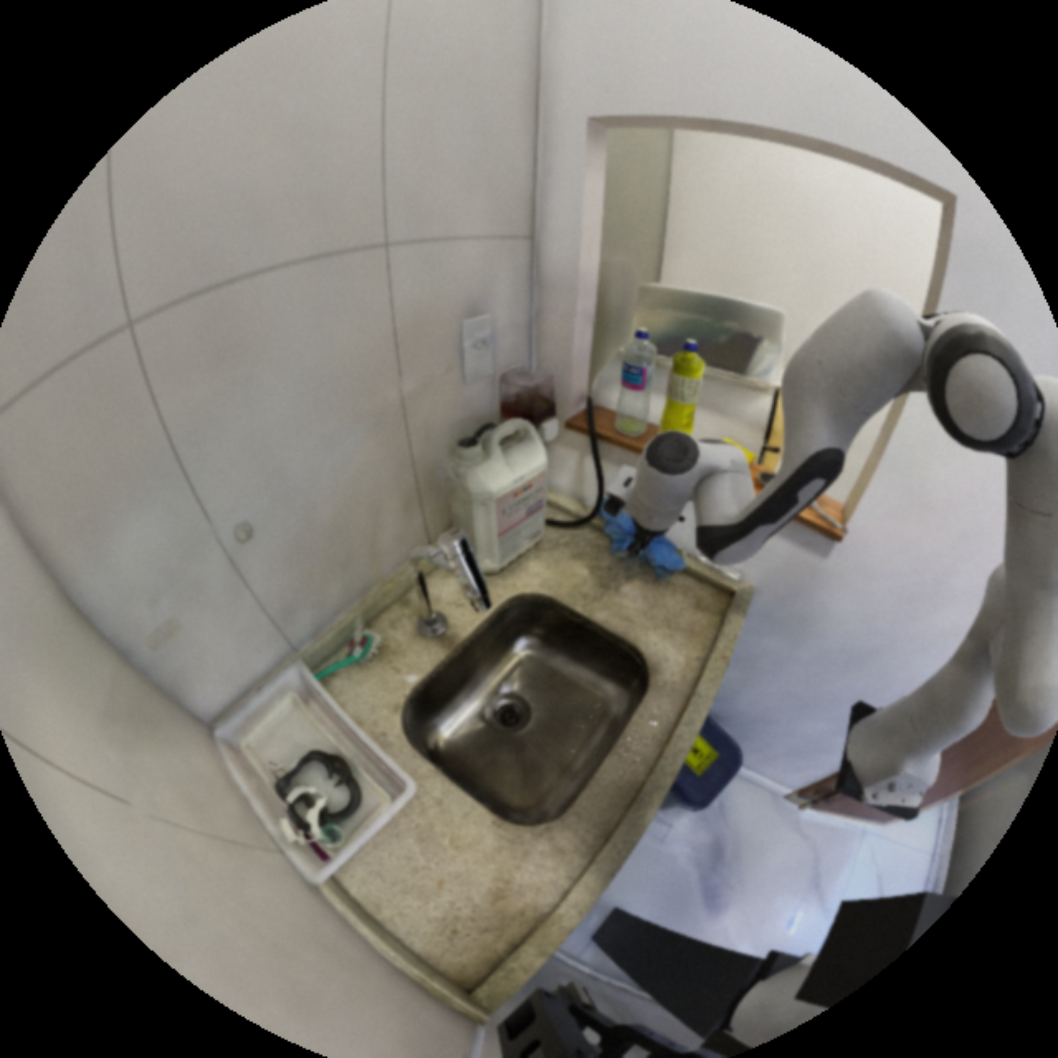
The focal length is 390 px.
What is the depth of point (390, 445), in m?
0.576
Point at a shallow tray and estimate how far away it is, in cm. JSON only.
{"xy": [276, 738], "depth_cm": 44.8}
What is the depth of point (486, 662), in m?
0.772
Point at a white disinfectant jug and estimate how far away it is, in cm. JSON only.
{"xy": [505, 501], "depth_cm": 65.9}
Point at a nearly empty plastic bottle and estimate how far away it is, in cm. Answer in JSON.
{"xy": [632, 366], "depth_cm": 64.7}
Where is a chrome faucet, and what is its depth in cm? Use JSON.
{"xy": [462, 551], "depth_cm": 42.5}
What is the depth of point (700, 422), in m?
0.755
